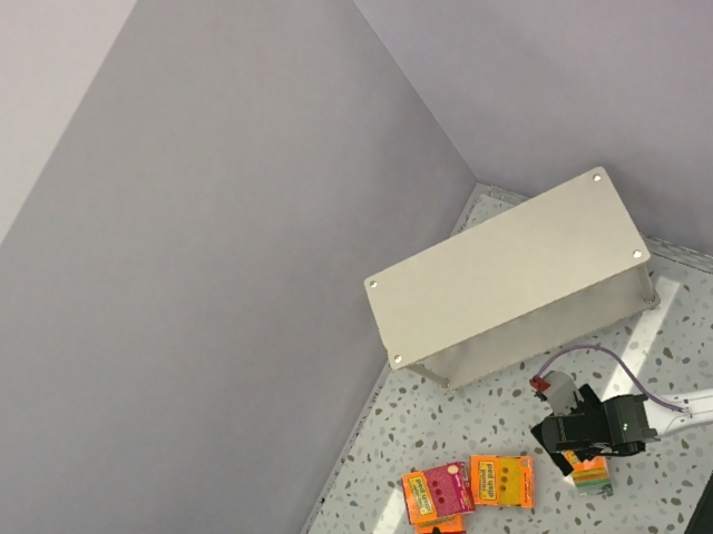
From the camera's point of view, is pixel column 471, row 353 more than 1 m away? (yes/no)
Yes.
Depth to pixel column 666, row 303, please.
1.51 m from the camera.
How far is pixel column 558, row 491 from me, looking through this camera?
Looks like 1.49 m.
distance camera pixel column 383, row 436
The camera is 1.69 m from pixel column 383, row 436.
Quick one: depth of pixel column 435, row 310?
Somewhere near 1.35 m.
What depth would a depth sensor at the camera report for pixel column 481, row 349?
That's 1.58 m.
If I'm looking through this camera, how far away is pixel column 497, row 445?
That's 1.57 m.
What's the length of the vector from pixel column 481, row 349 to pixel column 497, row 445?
Just about 0.21 m.
